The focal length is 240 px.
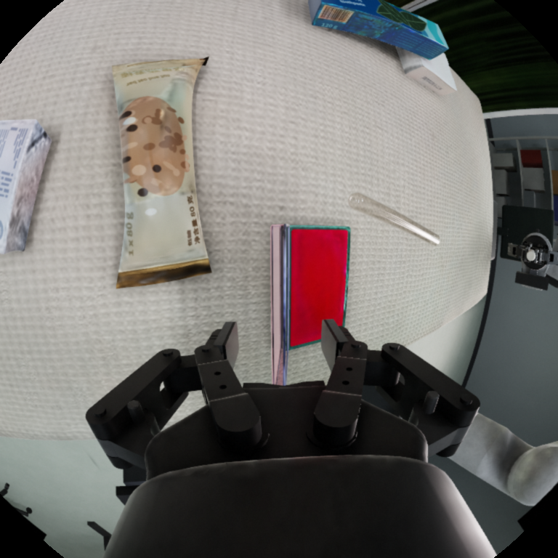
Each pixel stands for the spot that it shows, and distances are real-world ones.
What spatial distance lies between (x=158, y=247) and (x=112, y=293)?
61mm

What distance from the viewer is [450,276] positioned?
393 millimetres

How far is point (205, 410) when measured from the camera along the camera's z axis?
69 mm

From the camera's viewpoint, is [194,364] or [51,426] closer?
[194,364]

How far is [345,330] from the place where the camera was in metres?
0.141

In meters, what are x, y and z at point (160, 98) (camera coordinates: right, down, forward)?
(-0.082, -0.125, 0.121)

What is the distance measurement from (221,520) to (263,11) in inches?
13.85

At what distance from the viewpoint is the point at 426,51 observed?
0.196 meters

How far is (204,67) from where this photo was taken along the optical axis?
15.0 cm

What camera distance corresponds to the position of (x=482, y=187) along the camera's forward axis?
0.433 m

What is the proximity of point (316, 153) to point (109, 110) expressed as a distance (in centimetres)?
19.5

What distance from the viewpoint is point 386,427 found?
57 millimetres

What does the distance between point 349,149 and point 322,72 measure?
0.099 m

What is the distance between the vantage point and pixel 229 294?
0.683 ft

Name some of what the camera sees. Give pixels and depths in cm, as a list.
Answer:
- transparent glass cylinder (434, 238): 30.4 cm
- blue toothpaste box (352, 16): 15.4 cm
- beige snack packet (152, 231): 14.3 cm

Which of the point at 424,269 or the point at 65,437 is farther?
the point at 424,269

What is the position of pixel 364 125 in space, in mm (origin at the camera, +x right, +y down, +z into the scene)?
(101, -182, 236)
